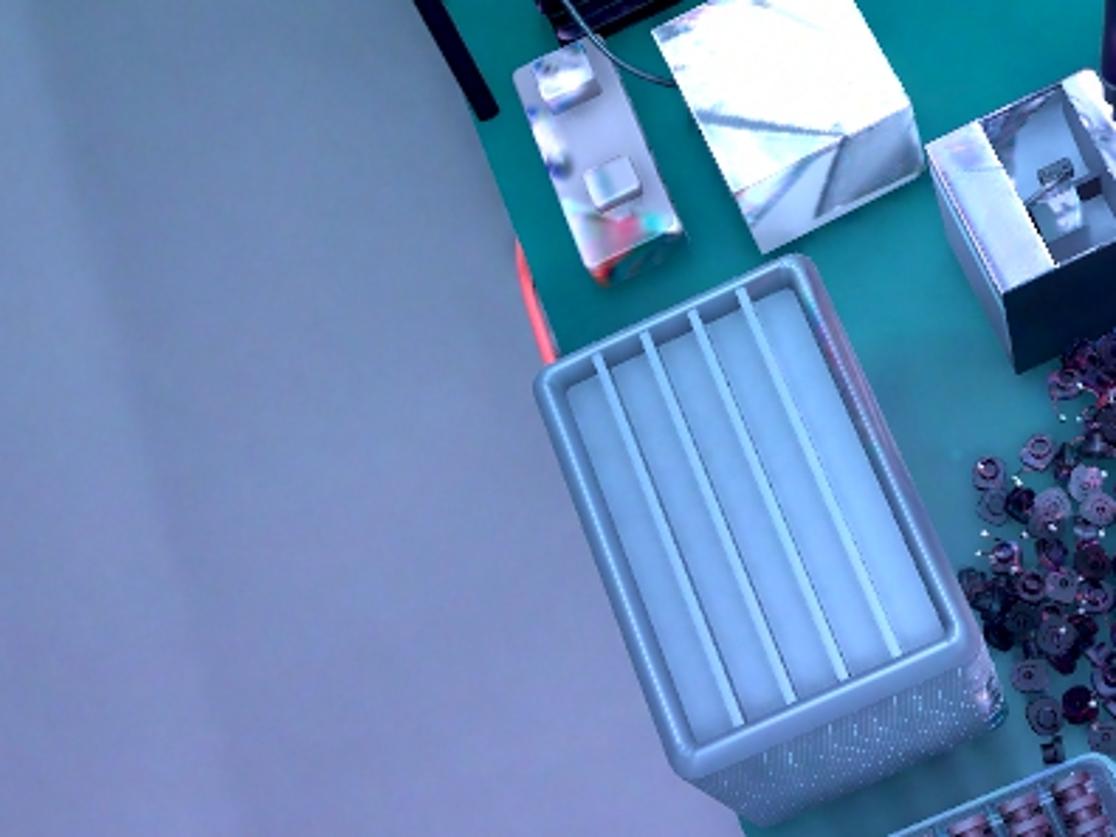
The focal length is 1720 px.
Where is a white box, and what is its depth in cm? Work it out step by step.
Location: (810, 139)
Opposite edges: (704, 143), (884, 53)
Span in pixels = sqrt((884 - 704)^2 + (143 - 53)^2) = 201 px
Physical span: about 14.4 cm
Depth = focal length * physical span / span in pixels = 1720 * 14.4 / 201 = 123.2 cm
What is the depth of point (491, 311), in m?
2.243
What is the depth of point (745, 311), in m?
1.075
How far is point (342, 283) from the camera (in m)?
2.309
